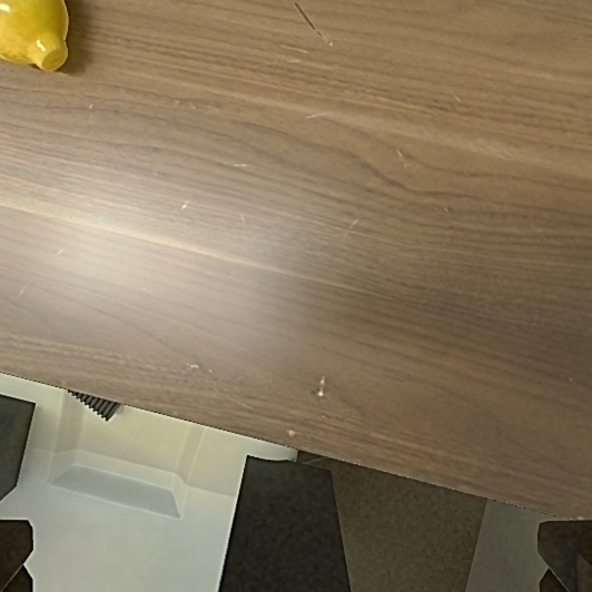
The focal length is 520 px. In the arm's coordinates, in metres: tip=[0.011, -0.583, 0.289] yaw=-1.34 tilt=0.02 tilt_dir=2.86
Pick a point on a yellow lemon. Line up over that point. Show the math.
Yellow lemon: pixel (17, 12)
Going straight down, the gripper lands at: (289, 316)
Offset right in the image ≈ -0.154 m
Offset up in the image ≈ 0.183 m
Image right, in the arm's axes = (cos(yaw), sin(yaw)) = (cos(-1.34), sin(-1.34)) = (0.229, -0.973)
Image up, in the arm's axes = (-sin(yaw), cos(yaw)) = (0.973, 0.229)
Move = offset right × image right + offset up × image up = -0.154 × (0.229, -0.973) + 0.183 × (0.973, 0.229) = (0.143, 0.192) m
New position = tip + move = (0.011, -0.583) + (0.143, 0.192) = (0.154, -0.391) m
Length of the move = √(0.143² + 0.192²) = 0.239 m
Lined up already (within 0.02 m)? 0.239 ≥ 0.02, so no
